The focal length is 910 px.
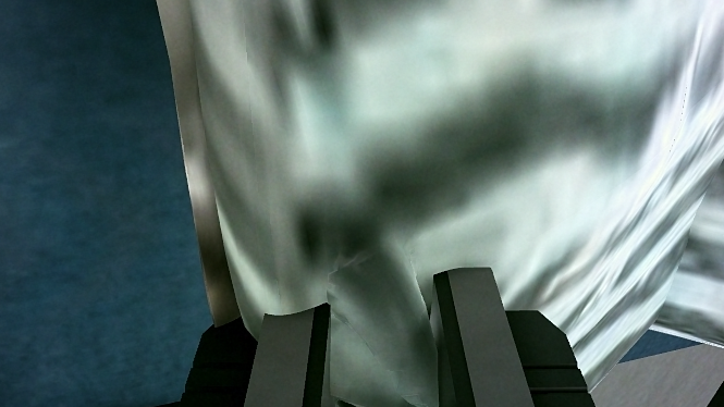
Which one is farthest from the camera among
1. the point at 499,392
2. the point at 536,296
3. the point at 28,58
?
the point at 28,58

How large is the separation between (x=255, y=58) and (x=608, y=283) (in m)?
0.092

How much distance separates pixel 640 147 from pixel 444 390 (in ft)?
0.148

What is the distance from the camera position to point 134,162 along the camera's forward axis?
11.89 inches

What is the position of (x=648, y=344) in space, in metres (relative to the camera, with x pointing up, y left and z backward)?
(-0.083, -0.168, -0.531)

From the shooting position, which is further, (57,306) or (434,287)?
(57,306)

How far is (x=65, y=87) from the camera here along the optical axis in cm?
27.4

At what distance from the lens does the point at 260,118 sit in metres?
0.080

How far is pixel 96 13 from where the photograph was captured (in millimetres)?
262

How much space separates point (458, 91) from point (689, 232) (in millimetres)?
117

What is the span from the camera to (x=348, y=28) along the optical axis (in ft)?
0.264

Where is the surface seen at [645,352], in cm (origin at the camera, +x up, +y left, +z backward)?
(-8.8, -16.8, -53.6)

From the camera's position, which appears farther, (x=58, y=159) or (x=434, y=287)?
(x=58, y=159)

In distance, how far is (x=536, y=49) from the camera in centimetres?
9.4

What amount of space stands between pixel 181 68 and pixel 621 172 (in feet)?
0.192

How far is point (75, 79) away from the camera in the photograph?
0.273 m

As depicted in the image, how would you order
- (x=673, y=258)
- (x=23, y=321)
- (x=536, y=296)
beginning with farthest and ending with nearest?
(x=23, y=321) → (x=673, y=258) → (x=536, y=296)

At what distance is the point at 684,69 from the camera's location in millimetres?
115

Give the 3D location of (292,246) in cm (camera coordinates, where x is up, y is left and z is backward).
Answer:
(-0.4, 0.7, -8.9)

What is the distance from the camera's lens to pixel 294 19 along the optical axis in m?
0.077

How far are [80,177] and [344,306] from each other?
22.5cm

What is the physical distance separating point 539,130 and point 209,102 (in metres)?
0.037

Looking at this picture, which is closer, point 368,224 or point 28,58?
point 368,224
